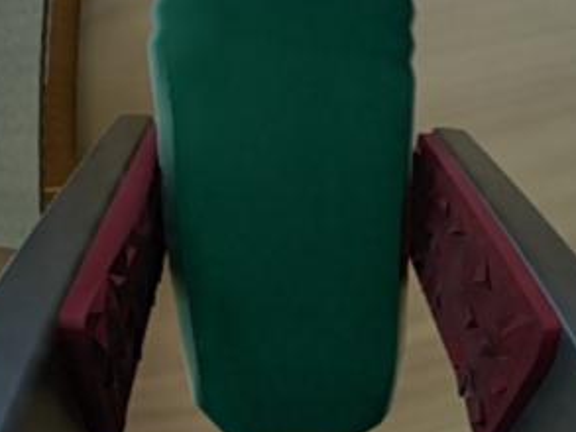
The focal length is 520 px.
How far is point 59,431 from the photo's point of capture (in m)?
0.033

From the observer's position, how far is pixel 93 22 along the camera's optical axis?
243 mm

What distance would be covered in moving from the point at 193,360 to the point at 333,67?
4.0cm

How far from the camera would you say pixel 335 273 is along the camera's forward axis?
6.0cm

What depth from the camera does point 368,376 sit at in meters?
0.066

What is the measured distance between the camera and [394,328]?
0.212 ft

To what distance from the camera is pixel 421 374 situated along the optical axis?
260mm

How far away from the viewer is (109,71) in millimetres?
246

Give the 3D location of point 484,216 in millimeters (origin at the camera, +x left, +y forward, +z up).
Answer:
(-20, 50, 0)

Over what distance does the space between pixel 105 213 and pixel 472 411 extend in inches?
1.59

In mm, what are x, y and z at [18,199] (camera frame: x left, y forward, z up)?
(82, 144, 5)

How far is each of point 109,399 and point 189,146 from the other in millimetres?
28

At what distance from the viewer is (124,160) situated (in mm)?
55

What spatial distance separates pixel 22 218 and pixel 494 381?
0.143 meters

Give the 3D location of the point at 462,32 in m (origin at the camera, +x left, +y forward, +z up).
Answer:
(-0.086, 0.233, 0.089)

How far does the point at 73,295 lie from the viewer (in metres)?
0.036

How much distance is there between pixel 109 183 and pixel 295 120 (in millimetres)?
21

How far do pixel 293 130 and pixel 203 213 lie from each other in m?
0.014
